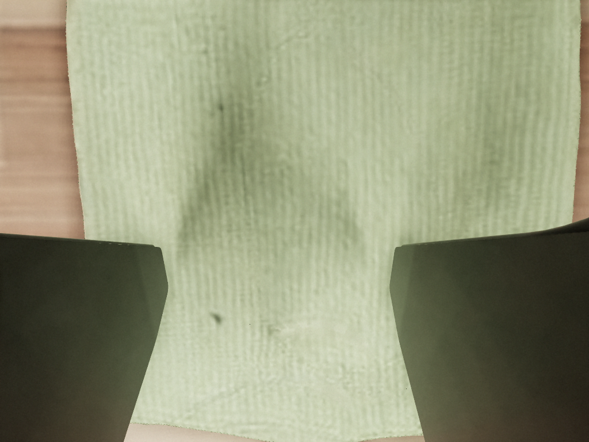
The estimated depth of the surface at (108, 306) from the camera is 8.3 cm.
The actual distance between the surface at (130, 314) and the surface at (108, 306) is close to 1.0 cm.
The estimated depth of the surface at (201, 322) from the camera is 12.9 cm.
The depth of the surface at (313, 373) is 13.2 cm.
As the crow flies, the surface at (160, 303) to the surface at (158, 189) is 2.5 cm.
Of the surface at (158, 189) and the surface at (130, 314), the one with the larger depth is the surface at (158, 189).
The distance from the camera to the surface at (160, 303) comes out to 11.2 cm.
